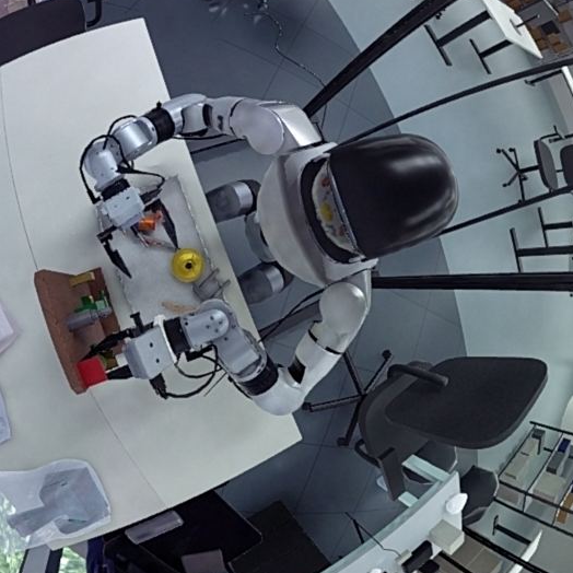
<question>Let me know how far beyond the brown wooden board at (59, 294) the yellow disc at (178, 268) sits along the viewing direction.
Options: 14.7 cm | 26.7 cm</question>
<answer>26.7 cm</answer>
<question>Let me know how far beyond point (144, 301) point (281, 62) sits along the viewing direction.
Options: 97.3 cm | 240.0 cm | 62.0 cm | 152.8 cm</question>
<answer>97.3 cm</answer>
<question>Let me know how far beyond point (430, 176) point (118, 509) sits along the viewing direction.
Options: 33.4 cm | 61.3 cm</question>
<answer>33.4 cm</answer>
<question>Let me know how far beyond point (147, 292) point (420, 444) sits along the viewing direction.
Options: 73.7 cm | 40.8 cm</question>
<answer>73.7 cm</answer>
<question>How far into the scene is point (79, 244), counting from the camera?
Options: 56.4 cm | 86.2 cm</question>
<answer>56.4 cm</answer>
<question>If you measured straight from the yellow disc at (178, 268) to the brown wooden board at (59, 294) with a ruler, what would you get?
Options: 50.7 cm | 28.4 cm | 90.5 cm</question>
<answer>28.4 cm</answer>
